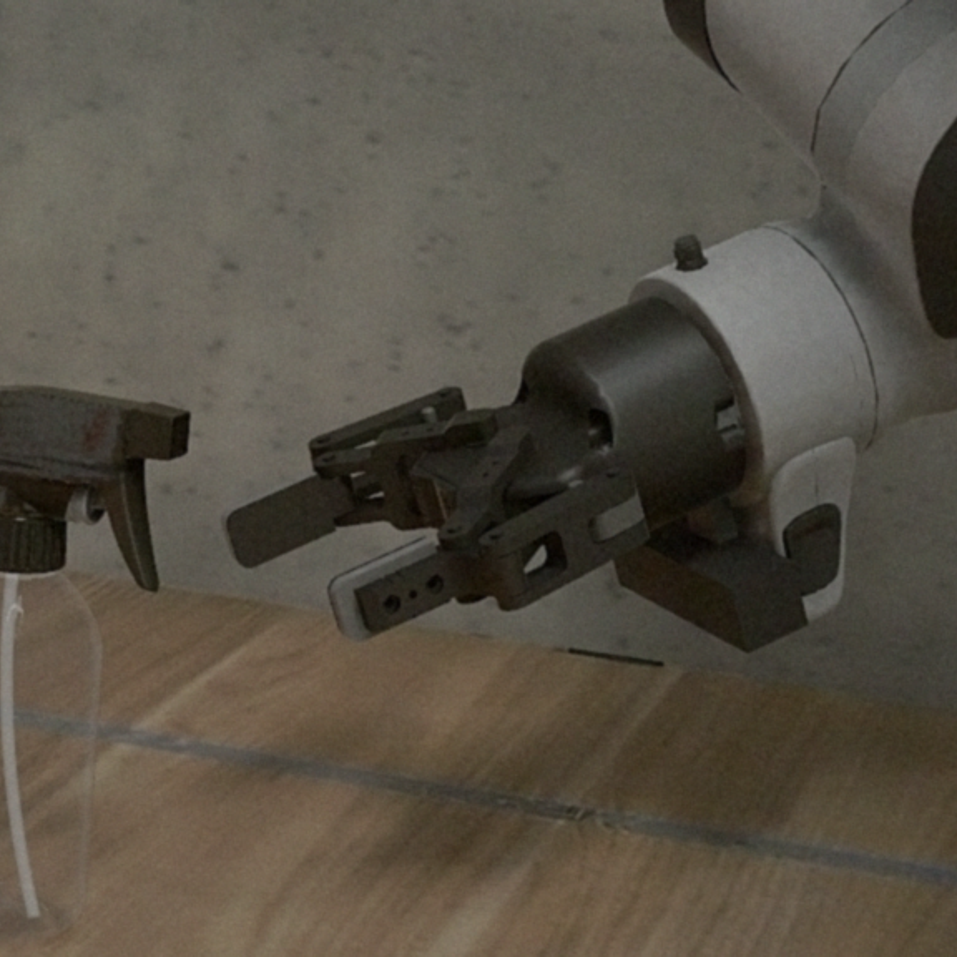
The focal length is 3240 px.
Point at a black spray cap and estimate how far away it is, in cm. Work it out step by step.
Position in the image: (20, 464)
Edges: (35, 573), (62, 388)
Size in the image = √((62 − 35)² + (573 − 388)²) = 187 px
Actual size ≈ 6.0 cm
Depth = focal length × actual size ÷ size in the image = 3240 × 6.0 ÷ 187 = 104.0 cm
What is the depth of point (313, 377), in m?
1.478
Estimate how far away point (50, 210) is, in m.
1.506
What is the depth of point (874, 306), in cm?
110.0
